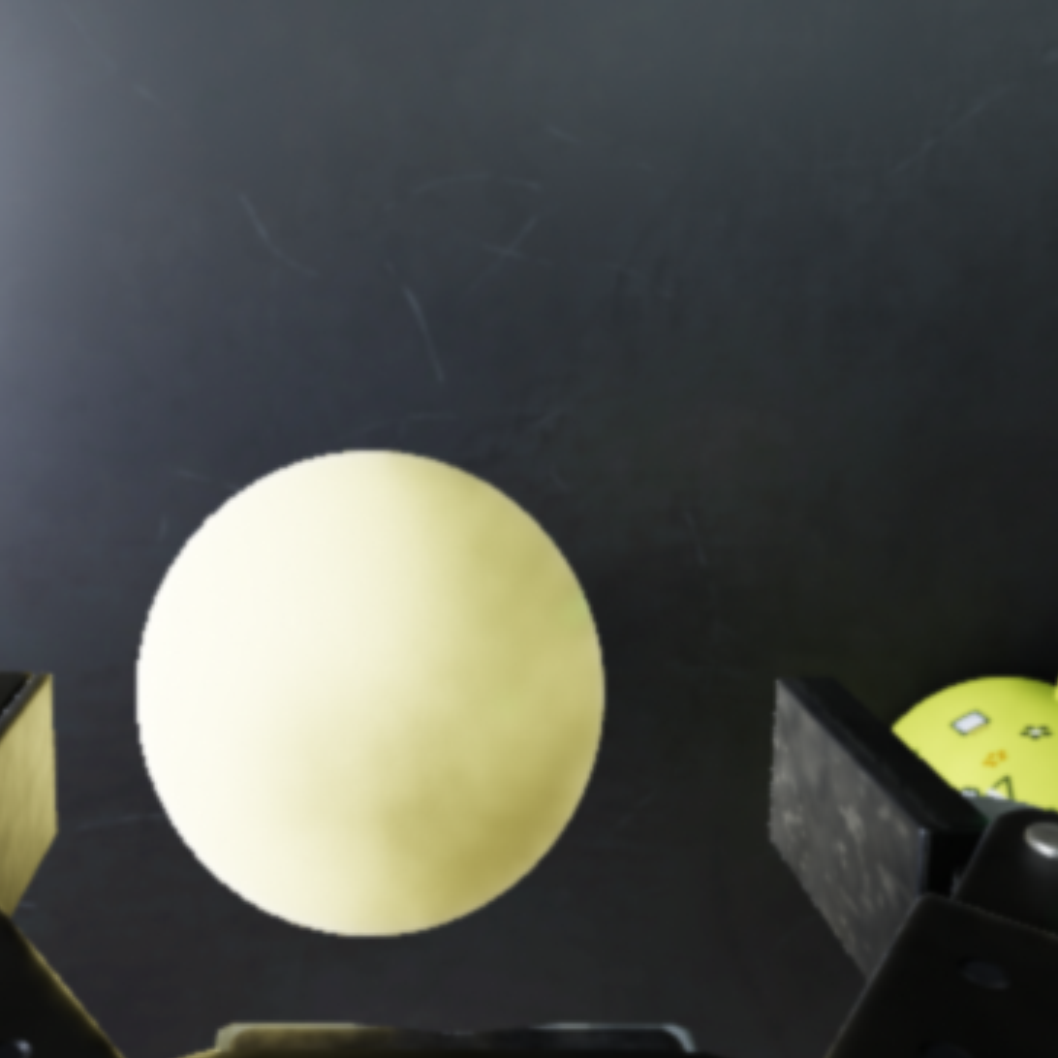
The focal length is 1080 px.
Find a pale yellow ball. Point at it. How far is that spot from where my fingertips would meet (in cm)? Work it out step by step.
Where the fingertips would meet: at (409, 702), depth ~ 14.6 cm
Pale yellow ball: at (292, 655), depth ~ 14.3 cm
Ahead = object depth - fingertip depth = 14.3 - 14.6 = -0.3 cm
Right of the fingertips ~ -1.6 cm
Down from the fingertips ~ -0.7 cm
Straight-line distance = sqrt(ahead**2 + right**2 + down**2) = sqrt((-0.3)**2 + (-1.6)**2 + (-0.7)**2) = 1.8 cm
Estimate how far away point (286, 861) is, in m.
0.145
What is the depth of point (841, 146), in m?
0.313
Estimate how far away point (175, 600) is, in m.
0.160
